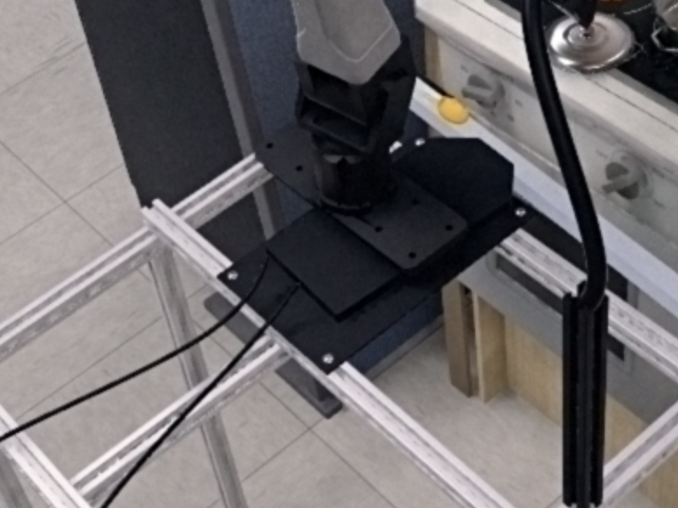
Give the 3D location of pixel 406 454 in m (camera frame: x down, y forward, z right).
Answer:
(0.146, 1.070, 0.049)

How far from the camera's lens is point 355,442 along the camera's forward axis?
6.381 feet

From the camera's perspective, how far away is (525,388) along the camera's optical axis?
6.363 feet

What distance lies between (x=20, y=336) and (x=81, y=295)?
0.210 feet

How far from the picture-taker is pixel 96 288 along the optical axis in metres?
1.239

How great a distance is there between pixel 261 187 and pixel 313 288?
0.557 m

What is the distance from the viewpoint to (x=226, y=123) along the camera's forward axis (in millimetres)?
1767

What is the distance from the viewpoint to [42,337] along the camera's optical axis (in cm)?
212.5

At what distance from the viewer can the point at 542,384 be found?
74.51 inches

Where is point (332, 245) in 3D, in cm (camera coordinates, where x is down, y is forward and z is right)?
(-0.7, 117.6, -0.5)

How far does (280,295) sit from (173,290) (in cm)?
18.3

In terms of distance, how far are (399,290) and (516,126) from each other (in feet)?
1.261

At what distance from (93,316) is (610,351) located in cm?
85.7

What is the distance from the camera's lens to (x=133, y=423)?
2006mm

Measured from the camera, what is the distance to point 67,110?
8.035ft

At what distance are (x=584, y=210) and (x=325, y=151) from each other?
35.9cm

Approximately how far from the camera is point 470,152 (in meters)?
1.227

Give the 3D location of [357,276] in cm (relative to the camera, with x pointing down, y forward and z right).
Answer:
(1.8, 115.2, 1.4)
